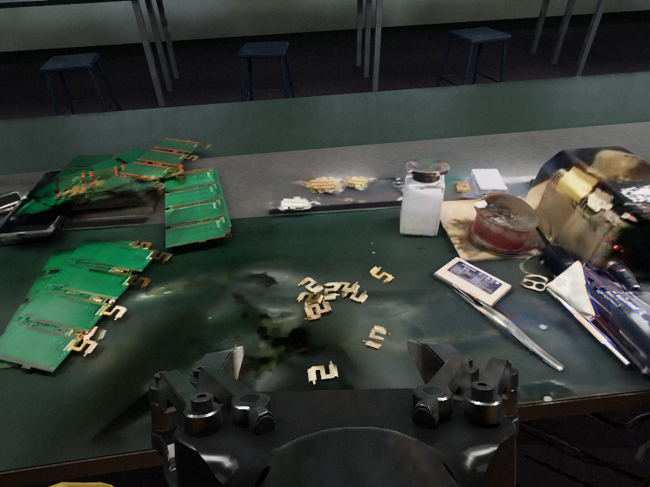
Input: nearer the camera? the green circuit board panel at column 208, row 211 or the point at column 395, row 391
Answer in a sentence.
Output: Of the green circuit board panel at column 208, row 211 and the point at column 395, row 391, the camera is closer to the point at column 395, row 391.
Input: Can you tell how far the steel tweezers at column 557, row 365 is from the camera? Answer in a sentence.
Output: The distance from the camera to the steel tweezers at column 557, row 365 is 0.409 m.
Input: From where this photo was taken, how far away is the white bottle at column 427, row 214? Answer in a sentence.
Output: In camera coordinates, the white bottle at column 427, row 214 has a depth of 0.558 m.
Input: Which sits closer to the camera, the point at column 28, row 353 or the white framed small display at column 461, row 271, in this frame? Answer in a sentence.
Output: In the comparison between the point at column 28, row 353 and the white framed small display at column 461, row 271, the closer to the camera is the point at column 28, row 353.
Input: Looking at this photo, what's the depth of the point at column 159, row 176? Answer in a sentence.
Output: In this image, the depth of the point at column 159, row 176 is roughly 0.679 m.
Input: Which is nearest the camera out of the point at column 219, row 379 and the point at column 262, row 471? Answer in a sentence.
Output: In this photo, of the point at column 219, row 379 and the point at column 262, row 471, the one closer to the camera is the point at column 262, row 471.
